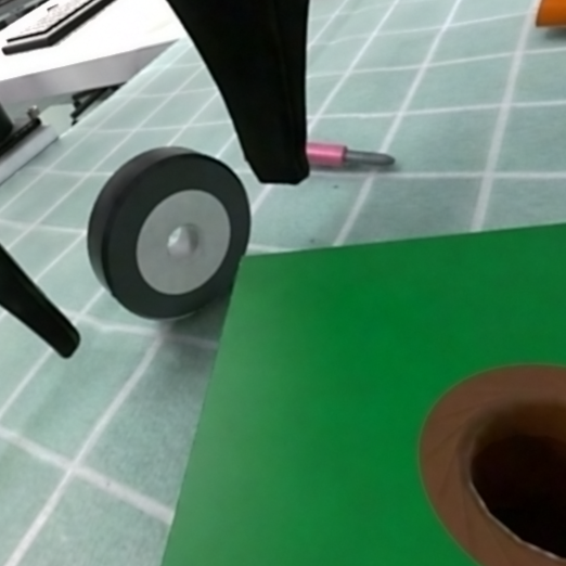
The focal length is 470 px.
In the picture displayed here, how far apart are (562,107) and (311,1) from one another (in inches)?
9.72

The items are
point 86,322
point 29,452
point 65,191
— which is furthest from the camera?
point 65,191

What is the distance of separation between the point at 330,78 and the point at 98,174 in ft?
0.45

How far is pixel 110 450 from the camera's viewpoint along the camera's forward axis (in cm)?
11.9

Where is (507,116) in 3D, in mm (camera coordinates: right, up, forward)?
(82, 62, 197)

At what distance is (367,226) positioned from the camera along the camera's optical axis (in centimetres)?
16.9

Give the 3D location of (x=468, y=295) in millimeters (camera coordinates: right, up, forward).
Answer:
(25, -2, 72)

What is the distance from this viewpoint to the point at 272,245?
0.559 ft

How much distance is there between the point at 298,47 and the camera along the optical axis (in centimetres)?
12.6

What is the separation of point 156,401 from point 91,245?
0.05m

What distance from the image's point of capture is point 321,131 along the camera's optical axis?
0.22 m

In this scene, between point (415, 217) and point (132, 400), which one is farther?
point (415, 217)

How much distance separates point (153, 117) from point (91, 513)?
246 mm

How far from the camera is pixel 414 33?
28.3cm

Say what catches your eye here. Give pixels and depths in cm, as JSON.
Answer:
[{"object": "wheel", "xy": [188, 196], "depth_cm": 13.0}, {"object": "keyboard", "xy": [90, 1], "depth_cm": 67.6}, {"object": "pink peg", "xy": [318, 153], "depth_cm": 19.4}]

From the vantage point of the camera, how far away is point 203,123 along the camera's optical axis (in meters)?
0.26

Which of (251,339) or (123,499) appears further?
(123,499)

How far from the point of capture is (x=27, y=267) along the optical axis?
0.20m
